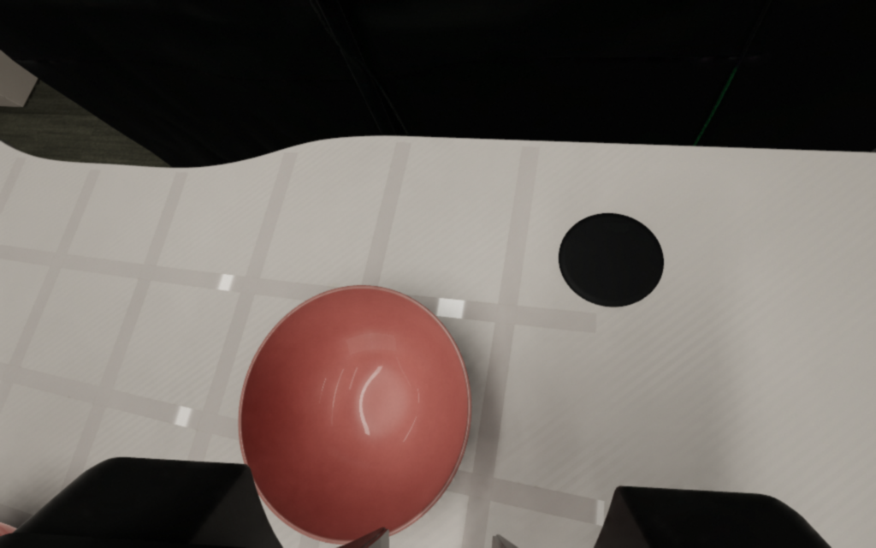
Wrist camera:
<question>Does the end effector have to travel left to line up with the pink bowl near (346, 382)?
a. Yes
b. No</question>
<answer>a</answer>
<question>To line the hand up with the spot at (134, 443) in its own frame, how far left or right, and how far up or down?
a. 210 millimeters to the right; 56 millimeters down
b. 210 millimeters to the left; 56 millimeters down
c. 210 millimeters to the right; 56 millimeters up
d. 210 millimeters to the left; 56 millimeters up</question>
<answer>b</answer>
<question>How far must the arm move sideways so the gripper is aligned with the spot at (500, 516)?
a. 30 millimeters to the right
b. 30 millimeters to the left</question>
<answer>a</answer>
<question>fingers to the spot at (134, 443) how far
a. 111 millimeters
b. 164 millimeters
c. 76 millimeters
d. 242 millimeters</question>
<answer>d</answer>
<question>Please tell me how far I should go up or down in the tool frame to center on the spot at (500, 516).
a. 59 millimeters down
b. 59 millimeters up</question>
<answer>a</answer>
